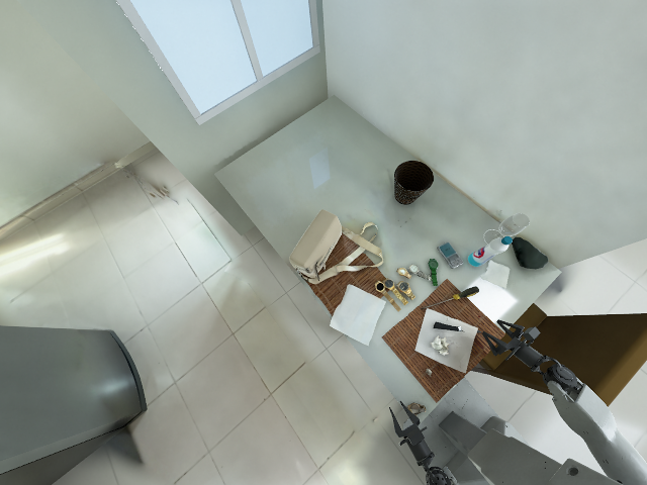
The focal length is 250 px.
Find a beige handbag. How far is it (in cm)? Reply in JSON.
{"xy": [311, 257], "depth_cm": 106.7}
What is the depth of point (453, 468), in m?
1.322
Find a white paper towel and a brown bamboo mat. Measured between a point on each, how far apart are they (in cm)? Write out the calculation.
White paper towel: pixel (459, 363), depth ≈ 103.0 cm
Brown bamboo mat: pixel (416, 361), depth ≈ 104.6 cm
Difference in the image plane ≈ 17.3 cm
Depth difference = 104.6 - 103.0 = 1.6 cm
Straight-line distance = √(difference in the image plane² + depth difference²) = √(17.3² + 1.6²) = 17.4 cm
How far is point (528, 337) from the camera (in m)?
0.803
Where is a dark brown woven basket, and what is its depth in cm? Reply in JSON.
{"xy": [409, 186], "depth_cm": 133.9}
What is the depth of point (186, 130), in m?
1.274
